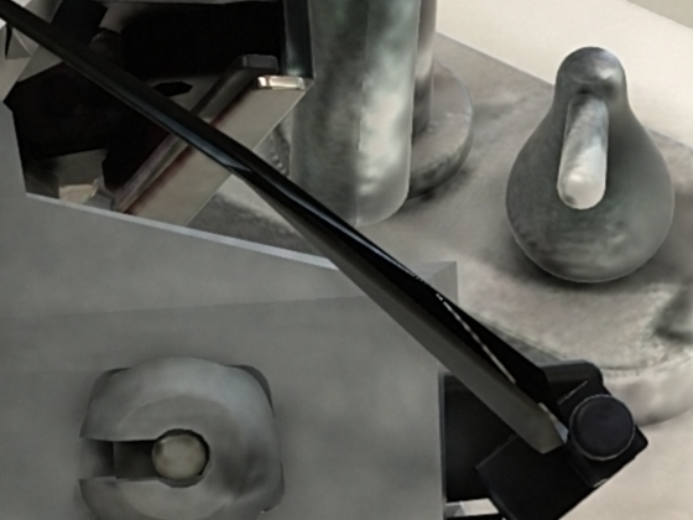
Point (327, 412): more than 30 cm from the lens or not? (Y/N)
Y
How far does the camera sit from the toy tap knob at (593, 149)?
Looks like 97 cm.
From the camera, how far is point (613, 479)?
It's about 100 cm away.
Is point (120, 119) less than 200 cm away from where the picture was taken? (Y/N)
Y
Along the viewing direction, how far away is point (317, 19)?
It's about 90 cm away.
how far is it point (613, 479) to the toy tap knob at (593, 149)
My estimate is 6 cm.
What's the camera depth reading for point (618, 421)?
63 cm from the camera.
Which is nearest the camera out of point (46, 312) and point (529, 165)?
Point (46, 312).
